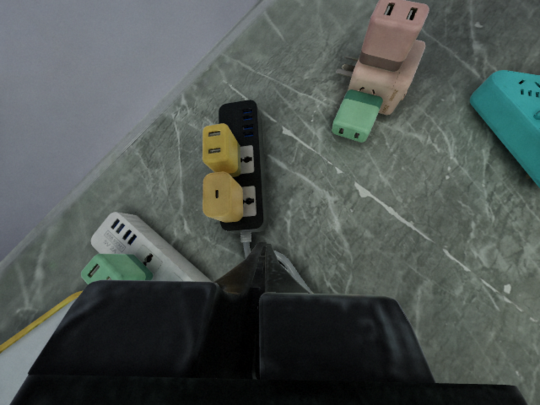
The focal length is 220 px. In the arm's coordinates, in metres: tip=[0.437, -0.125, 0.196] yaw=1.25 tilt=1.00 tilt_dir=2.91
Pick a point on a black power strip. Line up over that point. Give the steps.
Black power strip: at (255, 202)
Spot straight below the gripper: (281, 244)
Error right in the picture ≈ -0.025 m
Error up in the picture ≈ 0.043 m
Picture right, in the arm's axes = (cos(yaw), sin(yaw)) = (cos(1.25), sin(1.25)) = (0.315, 0.949)
Picture up, in the arm's axes = (-sin(yaw), cos(yaw)) = (-0.949, 0.315)
Move = error right × picture right + error up × picture up = -0.025 × (0.315, 0.949) + 0.043 × (-0.949, 0.315) = (-0.049, -0.010) m
Target = tip + move = (0.437, -0.125) + (-0.049, -0.010) = (0.388, -0.135) m
Length of the move = √((-0.049)² + (-0.010)²) = 0.050 m
Lined up before the move (within 0.02 m)? 0.050 ≥ 0.02, so no
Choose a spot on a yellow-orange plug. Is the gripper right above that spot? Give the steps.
Yellow-orange plug: at (218, 198)
Spot straight below the gripper: (281, 244)
Error right in the picture ≈ -0.051 m
Error up in the picture ≈ 0.039 m
Picture right, in the arm's axes = (cos(yaw), sin(yaw)) = (cos(1.25), sin(1.25)) = (0.315, 0.949)
Picture up, in the arm's axes = (-sin(yaw), cos(yaw)) = (-0.949, 0.315)
Move = error right × picture right + error up × picture up = -0.051 × (0.315, 0.949) + 0.039 × (-0.949, 0.315) = (-0.053, -0.036) m
Target = tip + move = (0.437, -0.125) + (-0.053, -0.036) = (0.384, -0.161) m
Length of the move = √((-0.053)² + (-0.036)²) = 0.064 m
Lined up (within 0.02 m)? 0.064 ≥ 0.02, so no
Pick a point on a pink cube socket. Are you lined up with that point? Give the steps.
Pink cube socket: at (371, 78)
Spot straight below the gripper: (281, 244)
Error right in the picture ≈ 0.098 m
Error up in the picture ≈ 0.168 m
Picture right, in the arm's axes = (cos(yaw), sin(yaw)) = (cos(1.25), sin(1.25)) = (0.315, 0.949)
Picture up, in the arm's axes = (-sin(yaw), cos(yaw)) = (-0.949, 0.315)
Move = error right × picture right + error up × picture up = 0.098 × (0.315, 0.949) + 0.168 × (-0.949, 0.315) = (-0.129, 0.146) m
Target = tip + move = (0.437, -0.125) + (-0.129, 0.146) = (0.308, 0.021) m
Length of the move = √((-0.129)² + 0.146²) = 0.195 m
Lined up (within 0.02 m)? 0.195 ≥ 0.02, so no
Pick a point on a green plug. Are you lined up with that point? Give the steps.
Green plug: at (357, 123)
Spot straight below the gripper: (281, 244)
Error right in the picture ≈ 0.086 m
Error up in the picture ≈ 0.129 m
Picture right, in the arm's axes = (cos(yaw), sin(yaw)) = (cos(1.25), sin(1.25)) = (0.315, 0.949)
Picture up, in the arm's axes = (-sin(yaw), cos(yaw)) = (-0.949, 0.315)
Move = error right × picture right + error up × picture up = 0.086 × (0.315, 0.949) + 0.129 × (-0.949, 0.315) = (-0.095, 0.122) m
Target = tip + move = (0.437, -0.125) + (-0.095, 0.122) = (0.342, -0.003) m
Length of the move = √((-0.095)² + 0.122²) = 0.155 m
Lined up (within 0.02 m)? 0.155 ≥ 0.02, so no
